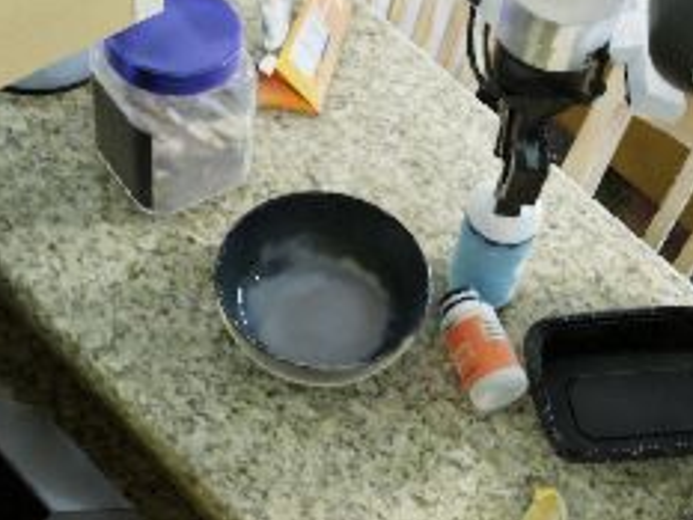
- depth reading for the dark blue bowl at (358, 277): 1.19 meters
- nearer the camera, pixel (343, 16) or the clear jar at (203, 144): the clear jar at (203, 144)
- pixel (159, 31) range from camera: 1.11 meters
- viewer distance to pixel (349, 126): 1.31 meters
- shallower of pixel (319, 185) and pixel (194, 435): pixel (194, 435)
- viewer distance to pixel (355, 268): 1.19 meters
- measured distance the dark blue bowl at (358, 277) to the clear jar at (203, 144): 0.18 meters
